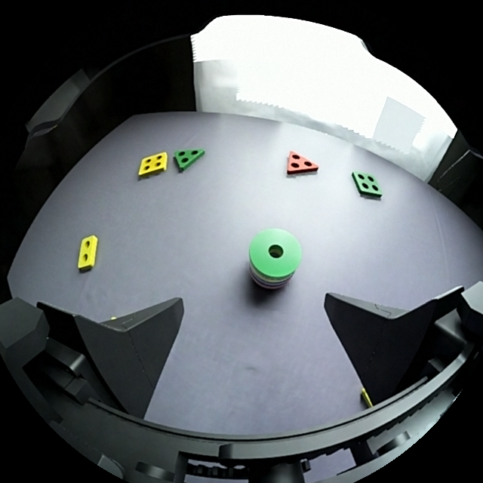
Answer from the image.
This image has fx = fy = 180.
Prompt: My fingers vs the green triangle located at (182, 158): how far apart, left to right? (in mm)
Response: 102 mm left

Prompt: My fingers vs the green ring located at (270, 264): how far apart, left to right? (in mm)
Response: 15 mm right

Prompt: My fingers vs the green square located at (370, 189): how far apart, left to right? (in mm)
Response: 181 mm right

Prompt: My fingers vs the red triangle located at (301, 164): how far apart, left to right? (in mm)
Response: 77 mm right

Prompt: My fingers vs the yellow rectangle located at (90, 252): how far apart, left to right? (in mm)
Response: 207 mm left

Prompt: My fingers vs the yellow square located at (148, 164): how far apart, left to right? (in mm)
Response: 162 mm left

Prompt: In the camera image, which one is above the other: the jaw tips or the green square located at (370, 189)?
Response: the green square located at (370, 189)

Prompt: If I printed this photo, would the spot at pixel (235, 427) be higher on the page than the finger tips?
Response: no

